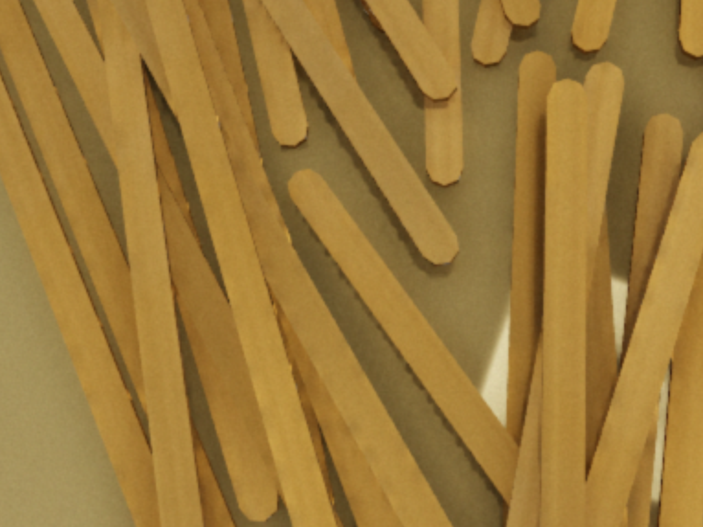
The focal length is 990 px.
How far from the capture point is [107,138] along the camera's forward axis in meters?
0.153

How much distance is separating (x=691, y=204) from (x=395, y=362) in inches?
1.86

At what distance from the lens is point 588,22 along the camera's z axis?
0.493ft

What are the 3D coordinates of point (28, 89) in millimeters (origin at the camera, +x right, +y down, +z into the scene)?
(-52, -28, 158)

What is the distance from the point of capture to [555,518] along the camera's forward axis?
0.128 m

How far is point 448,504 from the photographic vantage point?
138mm

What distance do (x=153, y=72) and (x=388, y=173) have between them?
0.133 feet

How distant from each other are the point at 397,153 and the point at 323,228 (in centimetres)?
1.6

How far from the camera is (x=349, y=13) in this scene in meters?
0.158

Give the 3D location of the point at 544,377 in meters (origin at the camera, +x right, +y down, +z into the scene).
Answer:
(0.026, 0.015, 0.132)

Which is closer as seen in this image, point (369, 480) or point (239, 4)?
point (369, 480)

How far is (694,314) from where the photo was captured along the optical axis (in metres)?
0.139

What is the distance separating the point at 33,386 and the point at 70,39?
55 mm

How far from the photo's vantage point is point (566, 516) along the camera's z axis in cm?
12.8

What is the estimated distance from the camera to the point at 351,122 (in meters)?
0.148

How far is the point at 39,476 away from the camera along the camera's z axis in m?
0.145

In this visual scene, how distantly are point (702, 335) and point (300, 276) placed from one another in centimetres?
5.7

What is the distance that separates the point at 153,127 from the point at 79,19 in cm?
2.3

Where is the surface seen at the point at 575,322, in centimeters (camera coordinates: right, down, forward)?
(3.0, 0.8, 13.3)
